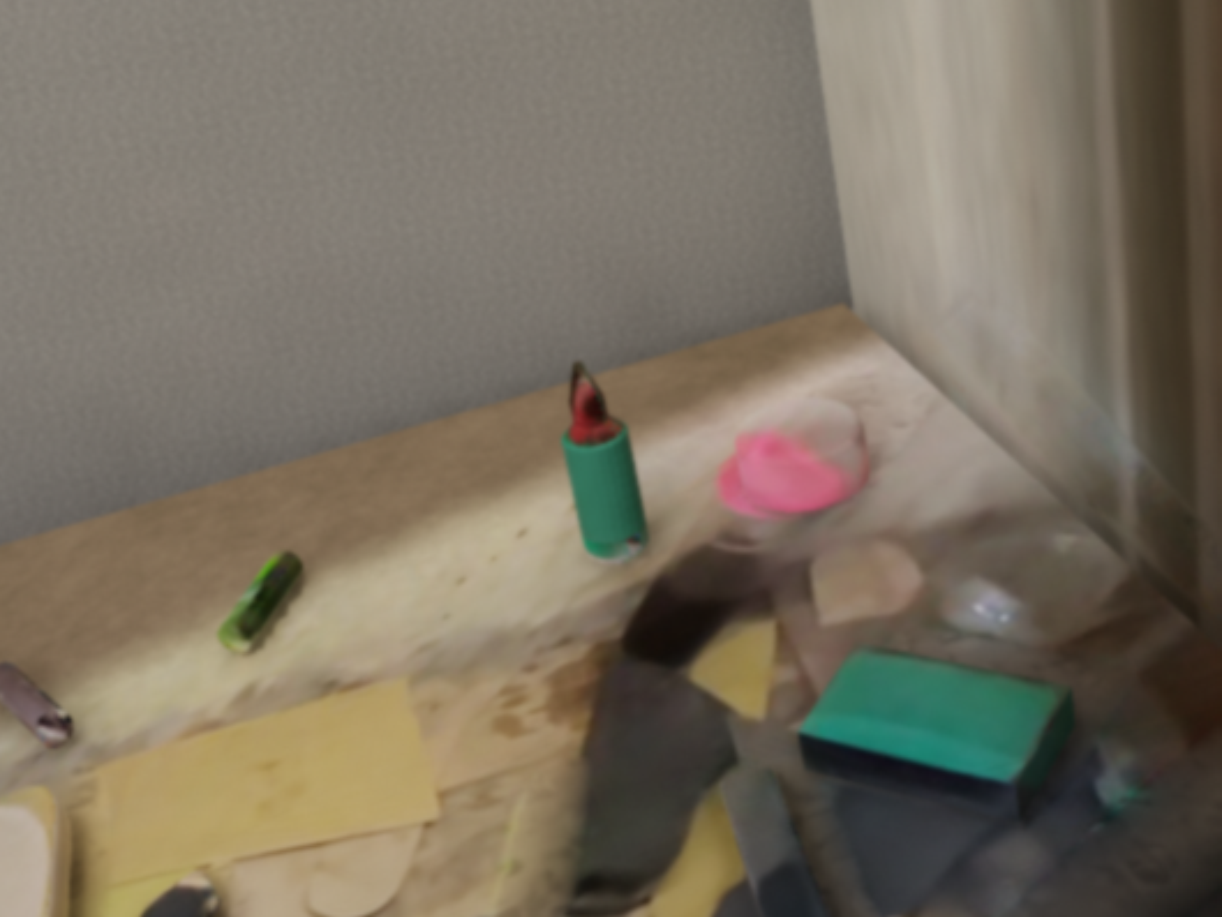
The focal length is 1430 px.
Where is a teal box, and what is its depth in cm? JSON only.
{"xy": [939, 714], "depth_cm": 68.8}
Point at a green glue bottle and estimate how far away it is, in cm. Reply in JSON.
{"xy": [611, 467], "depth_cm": 87.9}
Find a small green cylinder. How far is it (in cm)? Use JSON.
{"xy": [241, 624], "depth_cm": 91.4}
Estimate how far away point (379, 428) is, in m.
1.209
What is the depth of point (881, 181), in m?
1.079
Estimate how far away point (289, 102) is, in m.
1.091
